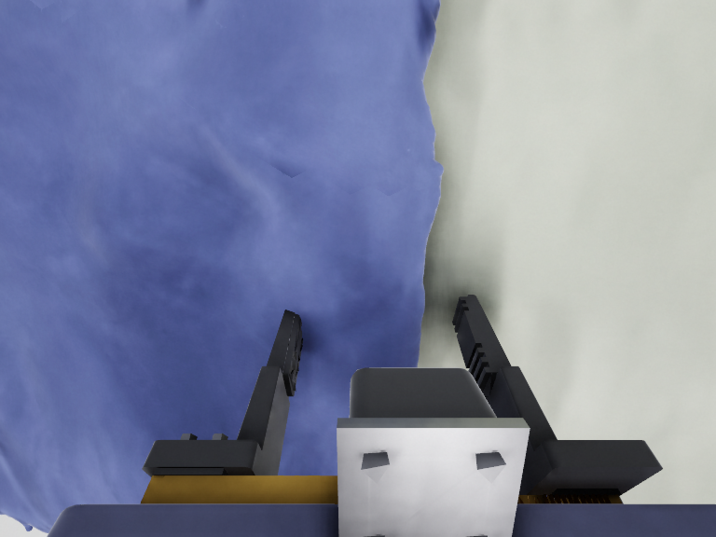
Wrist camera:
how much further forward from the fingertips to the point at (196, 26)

About 3.1 cm along the axis.

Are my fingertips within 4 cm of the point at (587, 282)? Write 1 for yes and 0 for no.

0

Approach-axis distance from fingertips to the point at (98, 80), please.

I'd say 3.4 cm.

